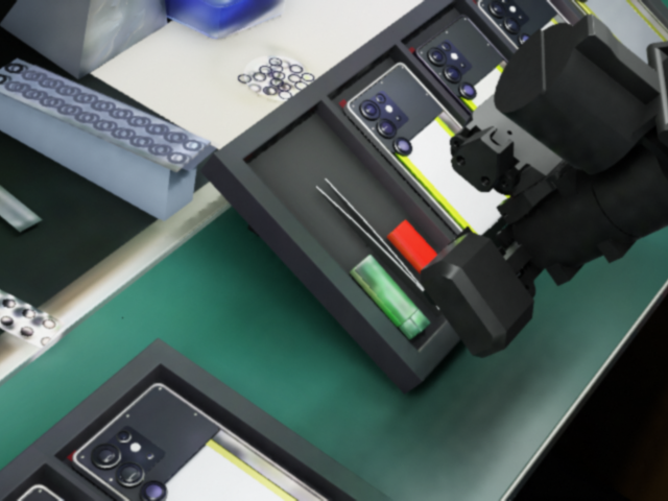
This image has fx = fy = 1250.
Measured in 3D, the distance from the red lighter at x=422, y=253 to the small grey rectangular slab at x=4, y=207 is 301 millimetres.
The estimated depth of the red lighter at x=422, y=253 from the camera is 894 millimetres.
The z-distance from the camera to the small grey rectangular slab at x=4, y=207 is 905 millimetres.
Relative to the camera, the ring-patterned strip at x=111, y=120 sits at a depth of 915 millimetres.
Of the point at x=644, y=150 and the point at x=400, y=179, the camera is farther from the point at x=400, y=179.
